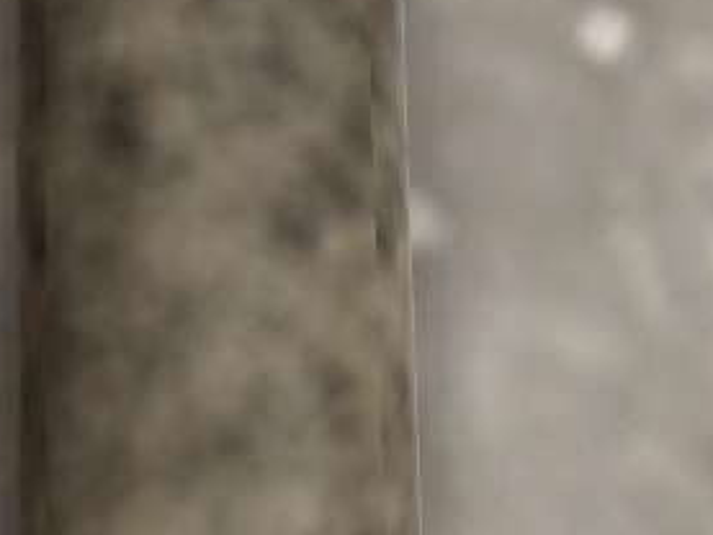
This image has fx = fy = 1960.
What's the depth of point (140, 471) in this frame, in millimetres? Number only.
110
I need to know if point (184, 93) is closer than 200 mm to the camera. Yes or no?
Yes
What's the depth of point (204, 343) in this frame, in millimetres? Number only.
111
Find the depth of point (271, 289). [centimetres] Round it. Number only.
11
